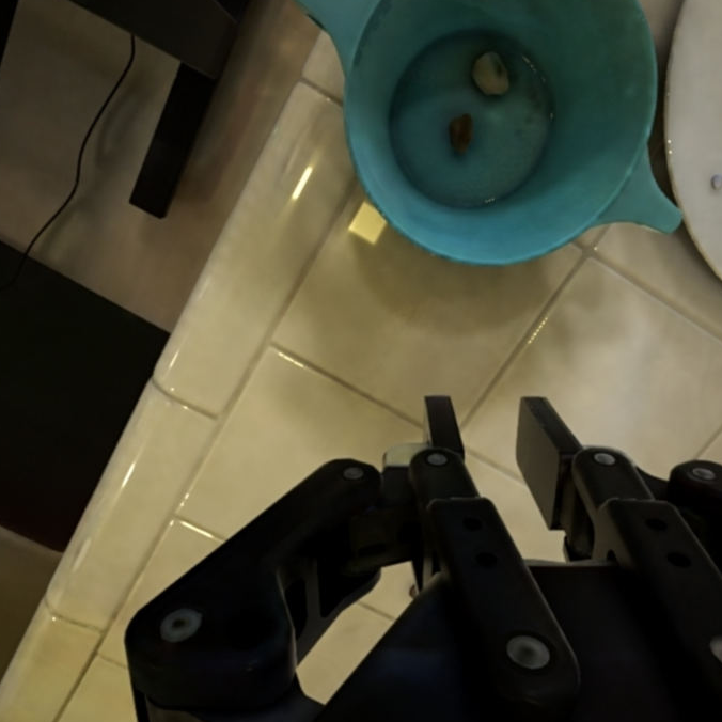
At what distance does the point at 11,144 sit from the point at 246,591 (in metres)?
1.32

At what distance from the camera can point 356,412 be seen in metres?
0.28

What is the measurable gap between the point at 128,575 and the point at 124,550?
0.057ft

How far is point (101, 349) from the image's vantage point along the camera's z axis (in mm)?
1256

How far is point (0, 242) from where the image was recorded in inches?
46.78

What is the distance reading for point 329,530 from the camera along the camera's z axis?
0.11m

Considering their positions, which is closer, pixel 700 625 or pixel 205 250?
pixel 700 625

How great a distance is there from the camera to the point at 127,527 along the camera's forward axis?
304 mm

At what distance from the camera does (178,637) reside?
0.08 metres

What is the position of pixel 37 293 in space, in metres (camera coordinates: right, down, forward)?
(-0.683, -0.143, 1.220)

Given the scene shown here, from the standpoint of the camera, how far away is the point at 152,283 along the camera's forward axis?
1.21 meters

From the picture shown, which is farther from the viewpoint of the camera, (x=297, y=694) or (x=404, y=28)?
(x=404, y=28)

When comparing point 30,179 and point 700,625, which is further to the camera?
point 30,179

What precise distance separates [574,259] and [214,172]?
3.340 ft

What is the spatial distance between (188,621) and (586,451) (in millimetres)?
89

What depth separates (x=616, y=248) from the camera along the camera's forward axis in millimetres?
251

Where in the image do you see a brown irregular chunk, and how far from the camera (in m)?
(458, 135), 0.226 m

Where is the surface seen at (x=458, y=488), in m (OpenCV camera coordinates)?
(0.019, 0.025, 0.111)
